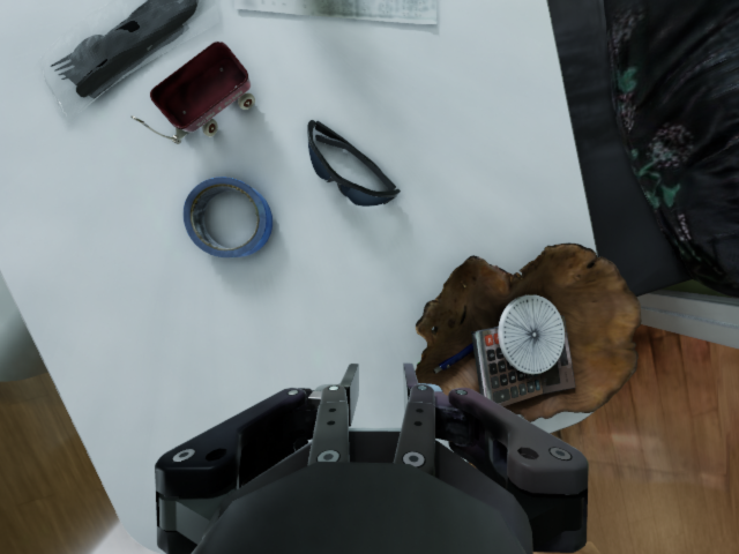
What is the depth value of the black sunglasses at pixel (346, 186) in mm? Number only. 322
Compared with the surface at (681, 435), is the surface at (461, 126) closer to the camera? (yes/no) yes
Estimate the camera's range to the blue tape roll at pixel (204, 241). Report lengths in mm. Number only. 337
